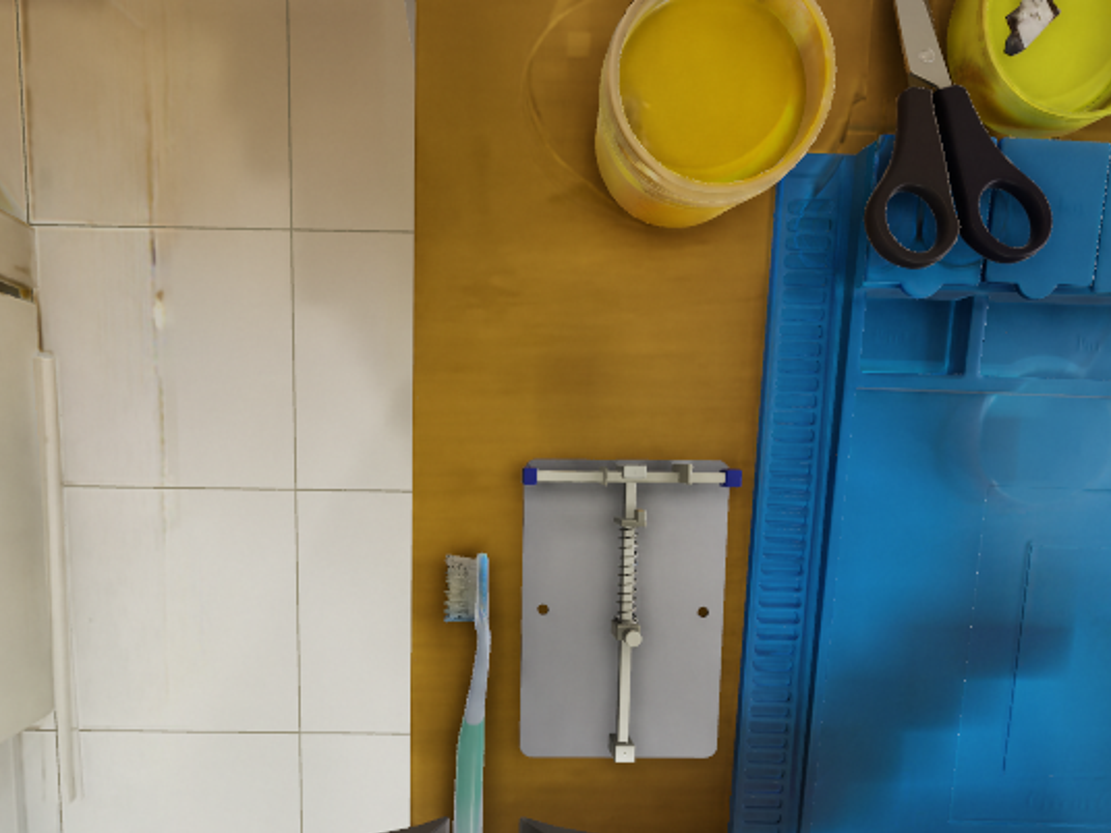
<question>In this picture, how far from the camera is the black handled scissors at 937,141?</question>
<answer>18.3 cm.</answer>
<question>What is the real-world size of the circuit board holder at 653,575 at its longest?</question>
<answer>11.8 cm.</answer>
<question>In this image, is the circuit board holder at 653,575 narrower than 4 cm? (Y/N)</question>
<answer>N.</answer>
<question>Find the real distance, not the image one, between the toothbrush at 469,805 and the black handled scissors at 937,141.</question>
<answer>28.8 cm.</answer>
